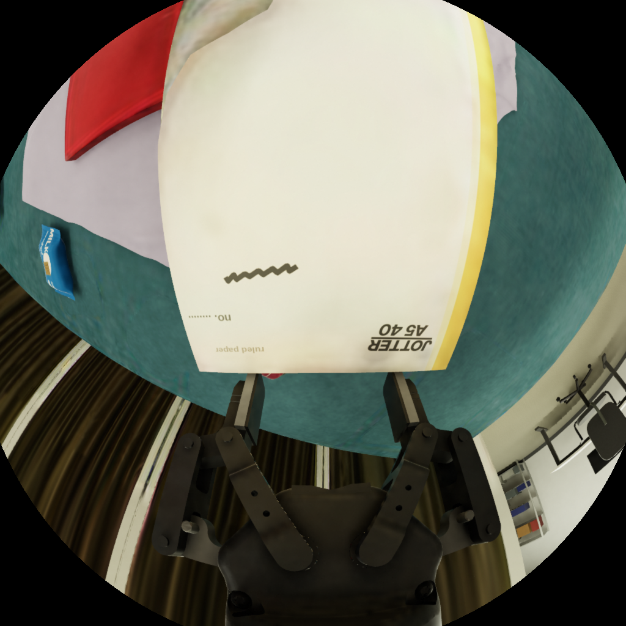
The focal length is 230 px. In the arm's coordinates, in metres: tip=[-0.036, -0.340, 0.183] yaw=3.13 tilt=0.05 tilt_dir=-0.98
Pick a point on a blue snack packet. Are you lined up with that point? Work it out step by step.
Blue snack packet: at (57, 250)
Where the gripper would land: (323, 303)
Gap right in the image ≈ -0.330 m
Gap up in the image ≈ 0.088 m
Image right, in the arm's axes = (cos(yaw), sin(yaw)) = (cos(3.13), sin(3.13)) = (-1.000, 0.012)
Image up, in the arm's axes = (-sin(yaw), cos(yaw)) = (-0.012, -1.000)
Move = gap right × image right + gap up × image up = -0.330 × (-1.000, 0.012) + 0.088 × (-0.012, -1.000) = (0.329, -0.092) m
New position = tip + move = (-0.036, -0.340) + (0.329, -0.092) = (0.293, -0.432) m
Length of the move = √(0.329² + (-0.092)²) = 0.342 m
Lined up (within 0.02 m)? 0.342 ≥ 0.02, so no
